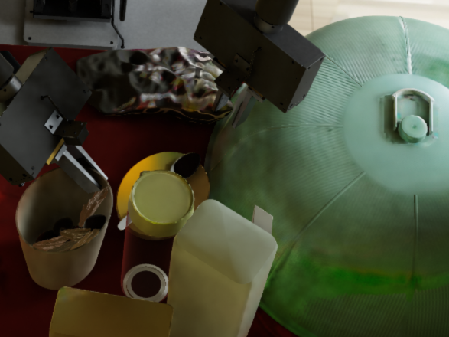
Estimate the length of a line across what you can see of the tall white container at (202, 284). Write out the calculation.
Physical size ≈ 11.7 cm
Opposite edges: (169, 274), (258, 303)
Size in pixels = sqrt((258 - 169)^2 + (303 - 274)^2) = 94 px
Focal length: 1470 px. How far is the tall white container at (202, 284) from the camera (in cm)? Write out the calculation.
Depth = focal length * physical size / size in pixels = 1470 * 11.7 / 94 = 183.0 cm
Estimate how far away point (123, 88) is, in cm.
208.5
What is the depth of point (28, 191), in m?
1.841
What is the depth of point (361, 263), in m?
1.905
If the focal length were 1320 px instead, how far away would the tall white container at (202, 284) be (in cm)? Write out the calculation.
Depth = focal length * physical size / size in pixels = 1320 * 11.7 / 94 = 164.3 cm
